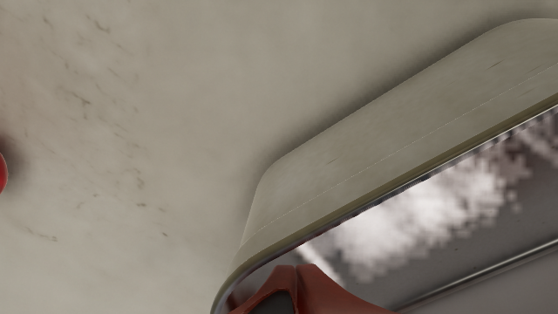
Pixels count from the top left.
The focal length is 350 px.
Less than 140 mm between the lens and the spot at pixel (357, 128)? Yes
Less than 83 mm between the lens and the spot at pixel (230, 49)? No
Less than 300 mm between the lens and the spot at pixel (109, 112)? Yes
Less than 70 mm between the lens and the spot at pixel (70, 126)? No
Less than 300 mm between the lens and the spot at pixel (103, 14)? Yes
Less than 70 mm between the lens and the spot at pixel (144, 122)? No
